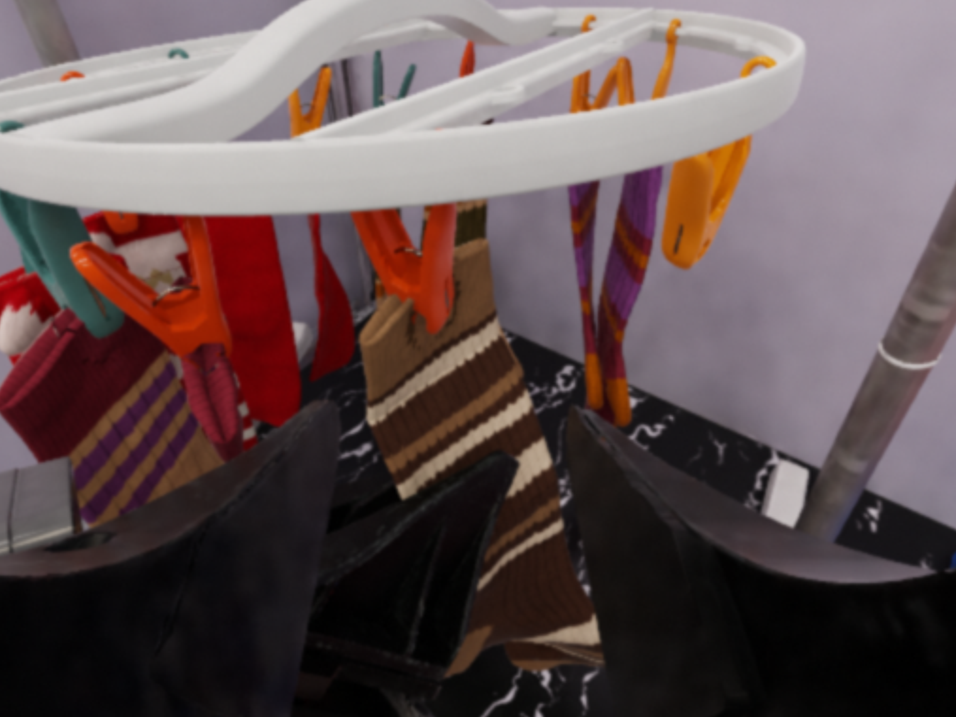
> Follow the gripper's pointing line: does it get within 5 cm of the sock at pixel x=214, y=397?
no
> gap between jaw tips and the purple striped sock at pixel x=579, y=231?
29.0 cm from the fingertips.
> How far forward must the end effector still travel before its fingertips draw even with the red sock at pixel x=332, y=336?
Around 27.6 cm forward.
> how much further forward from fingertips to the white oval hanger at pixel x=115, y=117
Roughly 7.0 cm ahead of the tips.
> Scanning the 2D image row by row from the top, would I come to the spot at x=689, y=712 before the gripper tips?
No.
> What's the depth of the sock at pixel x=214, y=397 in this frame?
Roughly 18.8 cm.
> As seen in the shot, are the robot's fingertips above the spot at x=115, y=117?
No.
